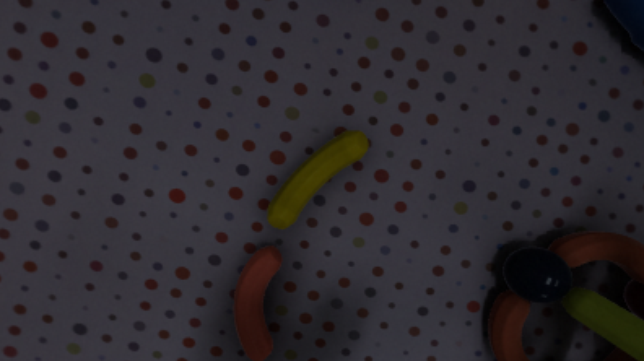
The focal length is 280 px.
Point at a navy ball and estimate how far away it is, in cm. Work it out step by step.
Pixel: (539, 282)
Edges: (517, 295), (557, 255)
Size in pixels = √((557 − 517)² + (295 − 255)²) = 57 px
True size ≈ 3.3 cm
Distance = focal length × true size ÷ size in pixels = 280 × 3.3 ÷ 57 = 16.2 cm
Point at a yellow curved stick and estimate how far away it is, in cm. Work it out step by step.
Pixel: (350, 145)
Edges: (268, 220), (362, 131)
Size in pixels = √((362 − 268)² + (220 − 131)²) = 129 px
True size ≈ 7.4 cm
Distance = focal length × true size ÷ size in pixels = 280 × 7.4 ÷ 129 = 16.1 cm
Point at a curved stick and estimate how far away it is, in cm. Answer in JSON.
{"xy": [506, 343], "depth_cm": 18.0}
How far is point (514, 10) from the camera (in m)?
0.175
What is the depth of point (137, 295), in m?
0.184
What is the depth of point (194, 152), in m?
0.176
